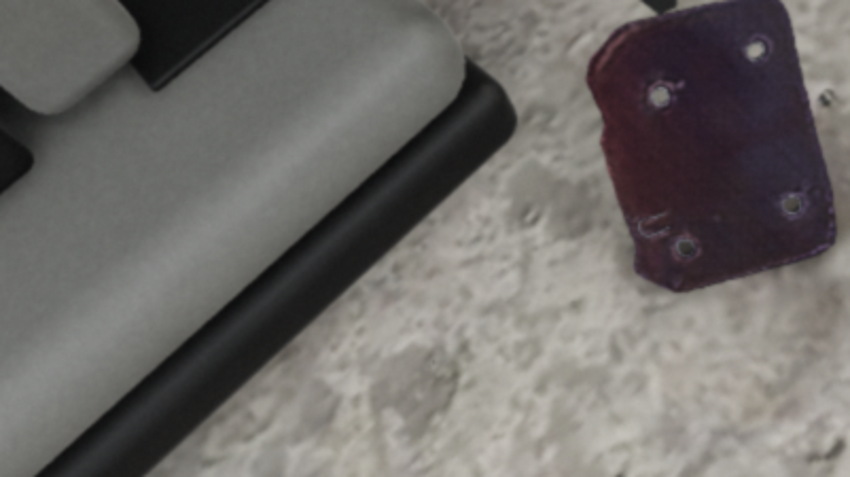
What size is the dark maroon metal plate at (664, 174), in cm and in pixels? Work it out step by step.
True size ~ 20.6 cm
Edge pixels: (677, 10), (743, 277)
Size in pixels = sqrt((743 - 677)**2 + (277 - 10)**2) = 275 px
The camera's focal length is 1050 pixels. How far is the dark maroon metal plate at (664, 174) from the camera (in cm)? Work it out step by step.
Distance from the camera = focal length * true size / size in pixels = 1050 * 20.6 / 275 = 78.7 cm
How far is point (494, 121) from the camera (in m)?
0.800
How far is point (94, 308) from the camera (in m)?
0.670
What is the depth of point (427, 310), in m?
0.833
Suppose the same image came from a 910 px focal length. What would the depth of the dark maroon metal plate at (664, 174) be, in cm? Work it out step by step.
Distance from the camera = focal length * true size / size in pixels = 910 * 20.6 / 275 = 68.2 cm
